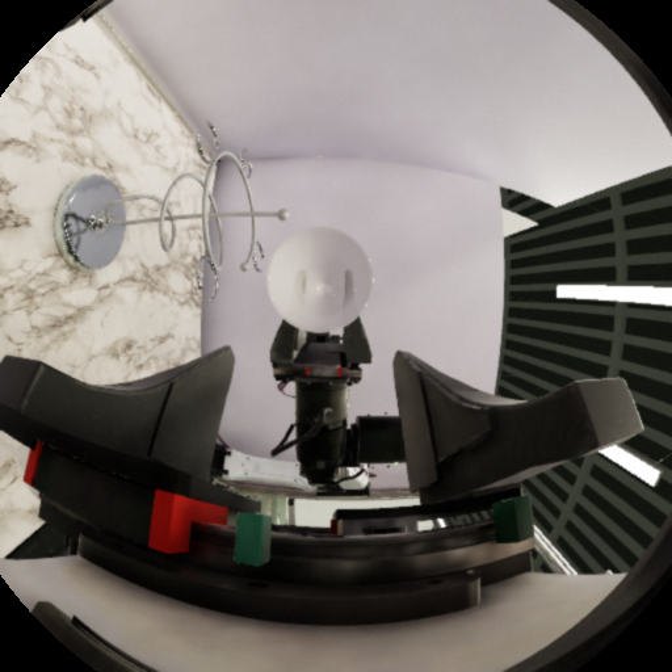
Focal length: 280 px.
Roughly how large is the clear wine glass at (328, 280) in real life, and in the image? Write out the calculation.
Physical size ≈ 5.4 cm
Endpoints: (266, 280), (374, 280)
Size in the image = 374 - 266 = 108 px
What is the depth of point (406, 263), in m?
0.789
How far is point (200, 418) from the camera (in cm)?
10.6
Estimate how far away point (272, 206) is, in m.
0.763
